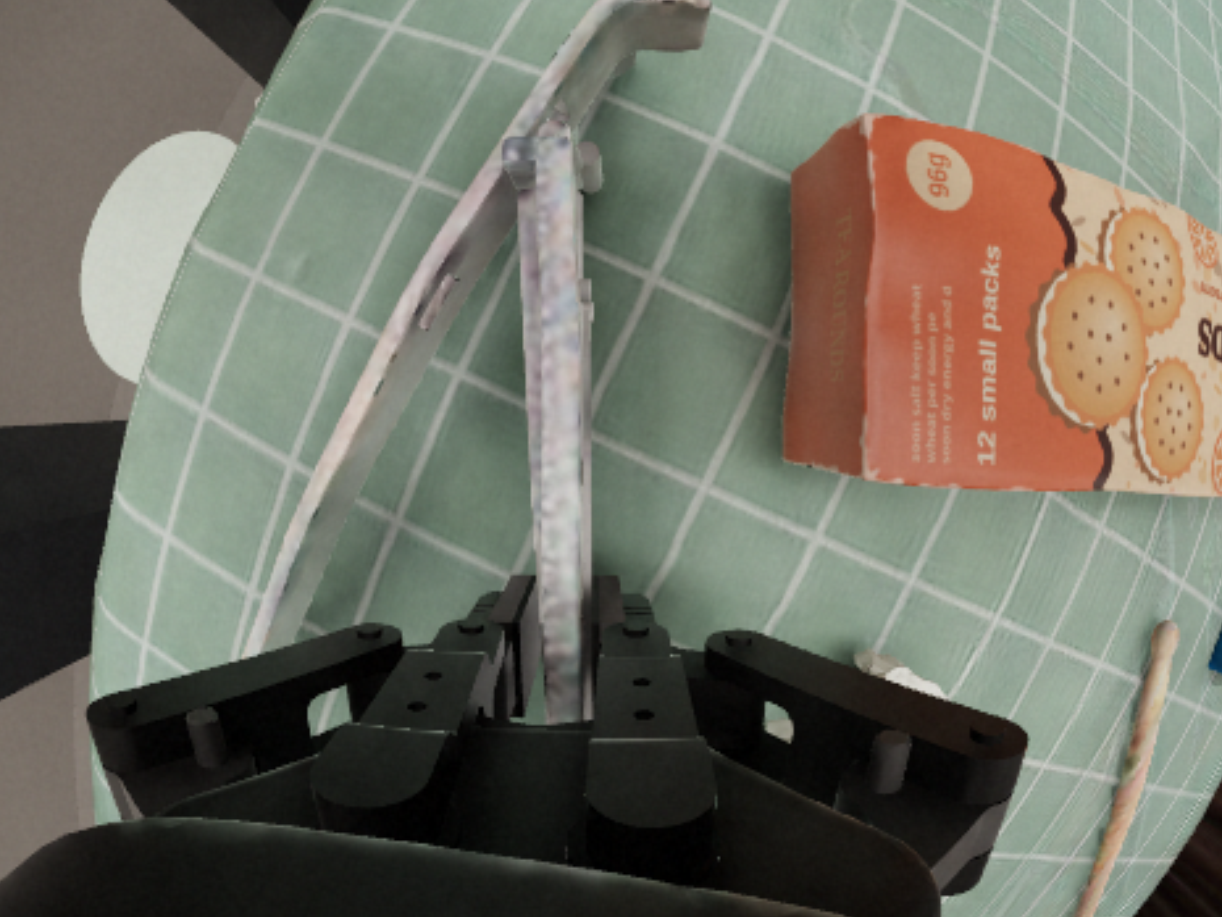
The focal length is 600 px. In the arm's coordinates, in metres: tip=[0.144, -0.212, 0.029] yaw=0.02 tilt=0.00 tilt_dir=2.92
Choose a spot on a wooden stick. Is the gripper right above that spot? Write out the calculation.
Wooden stick: pixel (1149, 721)
Spot straight below the gripper: (570, 587)
Error right in the picture: about 0.248 m
Error up in the picture: about -0.084 m
Picture right, in the arm's axes = (cos(yaw), sin(yaw)) = (cos(0.02), sin(0.02)) = (1.000, 0.020)
Picture up, in the arm's axes = (-sin(yaw), cos(yaw)) = (-0.020, 1.000)
Move = error right * picture right + error up * picture up = 0.248 * (1.000, 0.020) + (-0.084) * (-0.020, 1.000) = (0.250, -0.079) m
New position = tip + move = (0.144, -0.212) + (0.250, -0.079) = (0.394, -0.291) m
Distance to move = sqrt(0.250^2 + (-0.079)^2) = 0.262 m
Lined up (within 0.02 m)? 0.262 >= 0.02, so no
